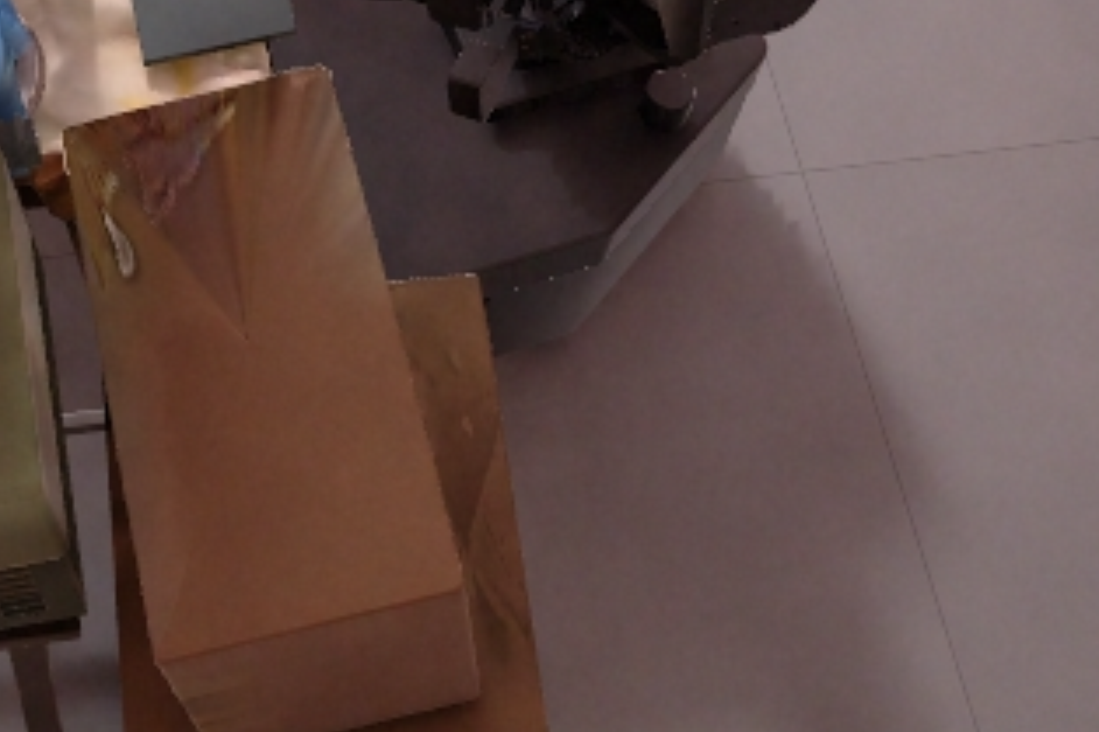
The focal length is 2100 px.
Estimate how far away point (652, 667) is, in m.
2.29
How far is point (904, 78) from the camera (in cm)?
267.8
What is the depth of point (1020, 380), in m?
2.48
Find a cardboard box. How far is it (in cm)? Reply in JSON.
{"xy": [351, 593], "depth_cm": 137.1}
